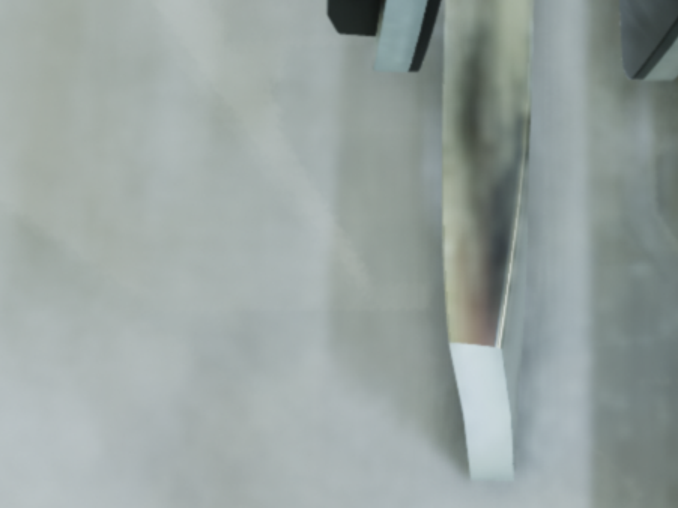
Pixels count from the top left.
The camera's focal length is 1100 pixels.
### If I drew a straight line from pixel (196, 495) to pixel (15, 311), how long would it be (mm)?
51

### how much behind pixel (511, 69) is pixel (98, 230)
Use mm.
38

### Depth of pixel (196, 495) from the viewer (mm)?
187

